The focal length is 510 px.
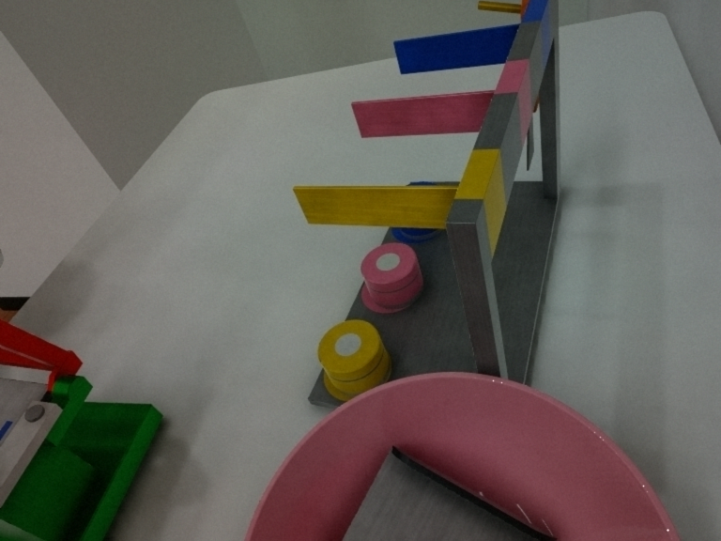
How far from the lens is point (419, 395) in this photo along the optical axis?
227 millimetres

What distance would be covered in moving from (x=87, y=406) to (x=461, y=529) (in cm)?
26.3

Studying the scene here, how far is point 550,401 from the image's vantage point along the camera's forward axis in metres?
0.197

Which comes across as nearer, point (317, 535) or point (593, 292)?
point (317, 535)

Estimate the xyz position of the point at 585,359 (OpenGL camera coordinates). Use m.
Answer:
(0.127, -0.050, -0.287)

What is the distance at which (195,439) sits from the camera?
324mm

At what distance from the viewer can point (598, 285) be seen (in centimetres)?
31.9

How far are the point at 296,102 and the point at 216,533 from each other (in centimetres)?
51.1

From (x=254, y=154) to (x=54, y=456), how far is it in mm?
382

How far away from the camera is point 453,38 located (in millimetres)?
281

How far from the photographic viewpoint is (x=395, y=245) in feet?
1.134

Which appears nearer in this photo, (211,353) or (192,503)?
(192,503)

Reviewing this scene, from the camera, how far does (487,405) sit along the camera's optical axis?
0.221m

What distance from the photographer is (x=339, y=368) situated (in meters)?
0.286

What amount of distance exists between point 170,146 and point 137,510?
48.1cm

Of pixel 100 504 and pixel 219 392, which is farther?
pixel 219 392

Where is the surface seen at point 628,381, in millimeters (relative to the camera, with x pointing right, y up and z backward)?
(143, -59, -271)
